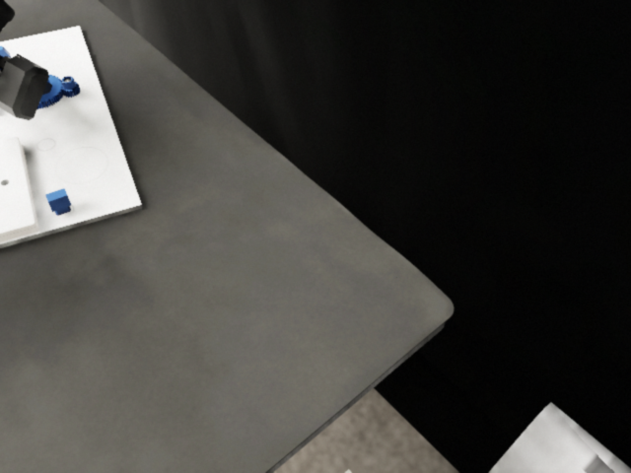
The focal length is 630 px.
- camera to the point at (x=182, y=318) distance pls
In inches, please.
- 24.6 inches
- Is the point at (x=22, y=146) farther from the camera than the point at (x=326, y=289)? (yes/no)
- yes
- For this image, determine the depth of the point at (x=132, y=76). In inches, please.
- 34.1 inches
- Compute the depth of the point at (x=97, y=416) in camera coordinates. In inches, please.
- 22.0 inches
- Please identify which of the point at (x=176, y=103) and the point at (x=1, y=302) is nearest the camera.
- the point at (x=1, y=302)
